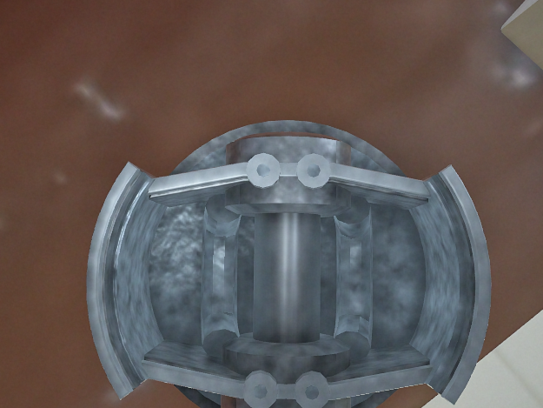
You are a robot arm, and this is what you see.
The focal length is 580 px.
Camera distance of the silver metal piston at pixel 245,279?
Roughly 9.3 centimeters.

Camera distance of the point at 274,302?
Roughly 8.1 centimeters.

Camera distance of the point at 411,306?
Roughly 9.2 centimeters.

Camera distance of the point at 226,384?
Roughly 7.6 centimeters.

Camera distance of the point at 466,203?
Roughly 7.2 centimeters.

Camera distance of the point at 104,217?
Roughly 7.3 centimeters.

